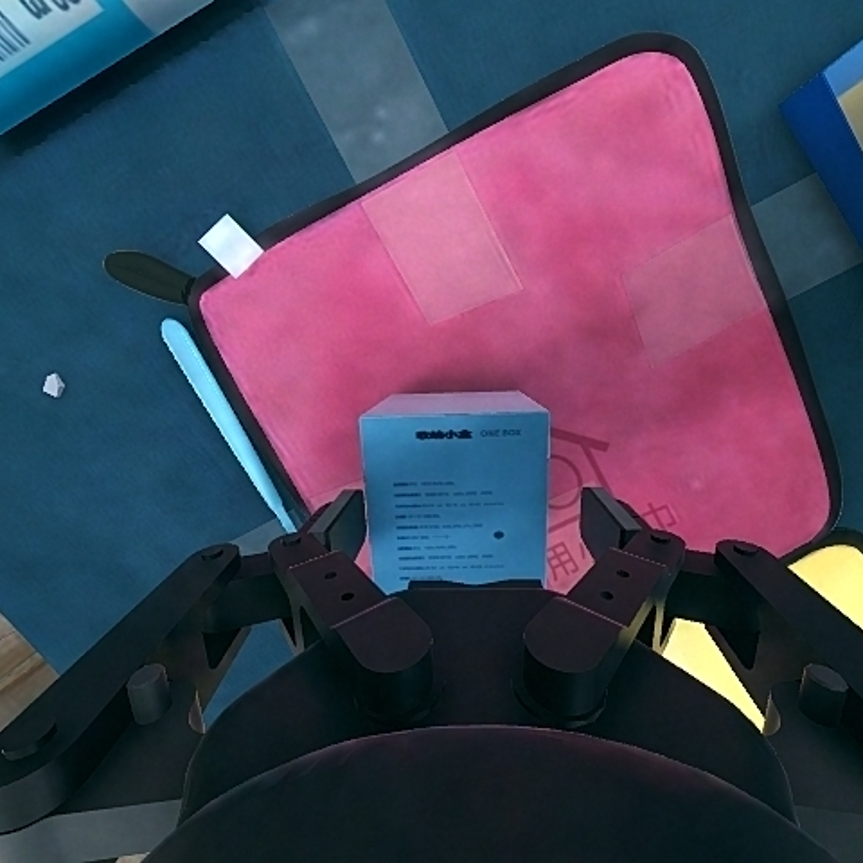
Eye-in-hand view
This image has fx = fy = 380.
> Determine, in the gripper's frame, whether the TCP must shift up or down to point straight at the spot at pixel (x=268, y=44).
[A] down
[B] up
B
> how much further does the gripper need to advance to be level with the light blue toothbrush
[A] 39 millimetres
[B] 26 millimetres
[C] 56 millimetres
C
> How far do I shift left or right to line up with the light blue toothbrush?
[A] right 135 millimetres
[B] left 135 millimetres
B
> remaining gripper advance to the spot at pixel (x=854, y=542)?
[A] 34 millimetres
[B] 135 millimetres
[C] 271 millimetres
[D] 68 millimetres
D
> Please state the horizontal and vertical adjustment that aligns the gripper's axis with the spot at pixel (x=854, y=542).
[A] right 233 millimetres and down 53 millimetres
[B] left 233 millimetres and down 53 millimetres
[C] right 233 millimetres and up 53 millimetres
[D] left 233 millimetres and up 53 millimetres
A
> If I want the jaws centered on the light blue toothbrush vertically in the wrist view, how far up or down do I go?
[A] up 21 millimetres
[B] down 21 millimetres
A
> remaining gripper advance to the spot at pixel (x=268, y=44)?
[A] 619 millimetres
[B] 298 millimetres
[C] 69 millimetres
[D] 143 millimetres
C
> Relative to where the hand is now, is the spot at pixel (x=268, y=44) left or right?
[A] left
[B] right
A
